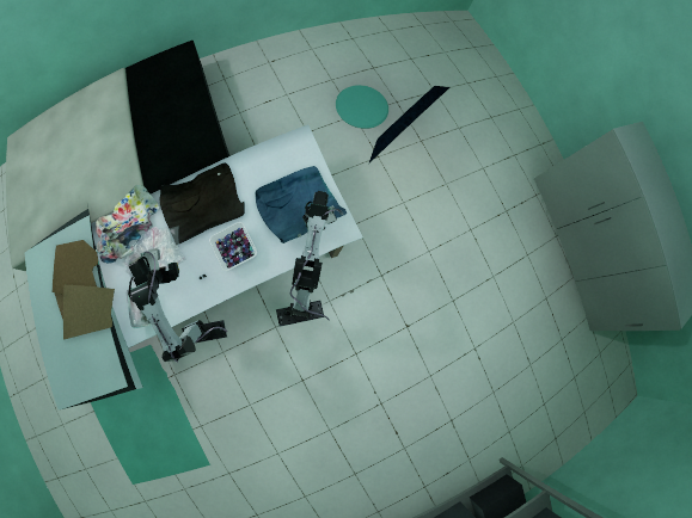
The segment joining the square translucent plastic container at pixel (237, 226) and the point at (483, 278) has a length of 1.5 meters.
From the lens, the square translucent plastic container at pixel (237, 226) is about 1.5 meters away.
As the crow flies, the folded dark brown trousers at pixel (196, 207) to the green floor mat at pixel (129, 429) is 1.4 meters.
